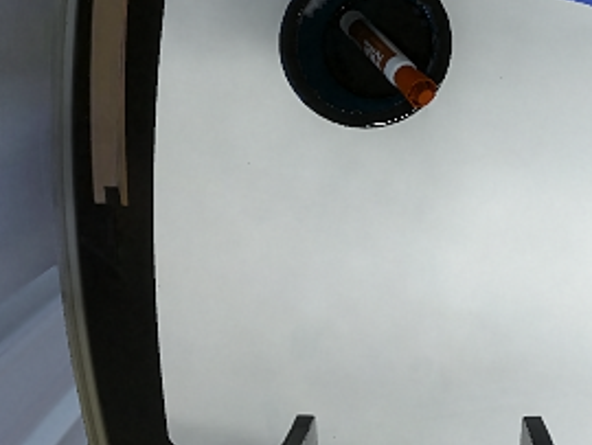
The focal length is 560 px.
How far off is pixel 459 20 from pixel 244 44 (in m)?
0.167

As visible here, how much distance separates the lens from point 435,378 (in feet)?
1.576

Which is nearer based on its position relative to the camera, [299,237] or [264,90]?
[264,90]

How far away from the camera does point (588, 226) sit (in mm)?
403

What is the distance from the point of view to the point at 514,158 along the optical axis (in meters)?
0.403

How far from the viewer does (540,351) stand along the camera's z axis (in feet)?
1.466

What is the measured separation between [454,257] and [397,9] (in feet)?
0.663

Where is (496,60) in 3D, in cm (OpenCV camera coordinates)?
(14.4, -12.3, 38.4)

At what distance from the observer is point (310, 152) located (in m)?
0.444

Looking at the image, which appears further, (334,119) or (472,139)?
(472,139)

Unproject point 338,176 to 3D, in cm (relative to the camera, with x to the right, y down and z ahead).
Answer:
(3.4, -3.7, 44.4)

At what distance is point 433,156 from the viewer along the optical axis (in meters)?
0.420

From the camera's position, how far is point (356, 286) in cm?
47.0

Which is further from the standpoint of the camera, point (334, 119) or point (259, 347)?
point (259, 347)

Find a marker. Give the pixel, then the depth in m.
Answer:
(358, 25), 0.361 m

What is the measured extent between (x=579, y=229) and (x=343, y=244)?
0.195m

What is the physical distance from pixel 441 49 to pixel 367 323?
0.257 meters

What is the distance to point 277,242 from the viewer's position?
0.476 metres
